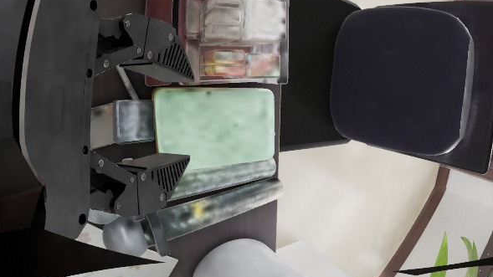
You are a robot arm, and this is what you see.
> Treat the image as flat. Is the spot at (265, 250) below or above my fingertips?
below
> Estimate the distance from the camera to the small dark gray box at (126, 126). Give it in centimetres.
22.6 centimeters
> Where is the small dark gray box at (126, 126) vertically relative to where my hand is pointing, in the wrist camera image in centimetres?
down: 0.6 centimeters
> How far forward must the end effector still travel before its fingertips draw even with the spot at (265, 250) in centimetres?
14.1 centimeters
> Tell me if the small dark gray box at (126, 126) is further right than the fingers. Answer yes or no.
no
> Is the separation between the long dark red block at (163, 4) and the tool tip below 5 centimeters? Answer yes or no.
no
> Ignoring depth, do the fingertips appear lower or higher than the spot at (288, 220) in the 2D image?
higher
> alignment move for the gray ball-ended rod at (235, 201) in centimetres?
right: 2.4 centimeters / down: 9.8 centimeters
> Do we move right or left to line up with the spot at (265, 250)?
right
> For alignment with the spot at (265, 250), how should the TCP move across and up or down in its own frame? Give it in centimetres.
right: 5.6 centimeters / down: 18.2 centimeters
